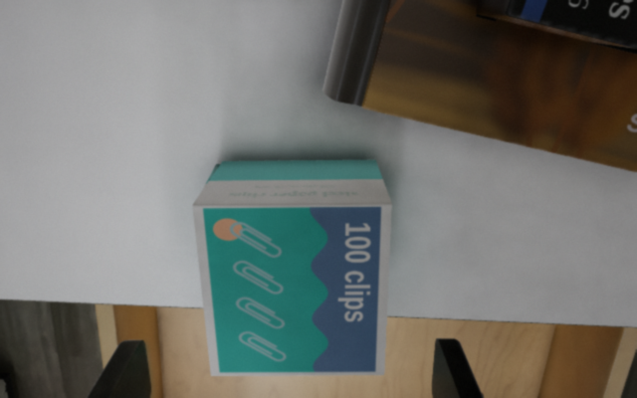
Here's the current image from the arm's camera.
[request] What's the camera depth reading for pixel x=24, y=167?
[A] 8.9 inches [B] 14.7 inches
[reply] A
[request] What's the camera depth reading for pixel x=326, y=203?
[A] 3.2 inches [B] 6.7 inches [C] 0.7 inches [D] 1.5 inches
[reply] B
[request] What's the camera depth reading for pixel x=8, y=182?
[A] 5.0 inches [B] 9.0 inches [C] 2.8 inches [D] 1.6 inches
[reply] B
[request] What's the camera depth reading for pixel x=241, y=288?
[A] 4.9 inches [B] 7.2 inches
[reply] B
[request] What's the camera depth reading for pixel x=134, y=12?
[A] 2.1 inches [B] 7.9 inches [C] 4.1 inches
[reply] B
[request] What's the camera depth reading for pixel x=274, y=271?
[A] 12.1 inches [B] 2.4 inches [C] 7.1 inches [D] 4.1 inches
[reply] C
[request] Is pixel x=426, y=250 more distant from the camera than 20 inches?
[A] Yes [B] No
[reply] B
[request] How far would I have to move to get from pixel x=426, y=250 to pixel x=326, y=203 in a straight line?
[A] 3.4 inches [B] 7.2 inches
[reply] A
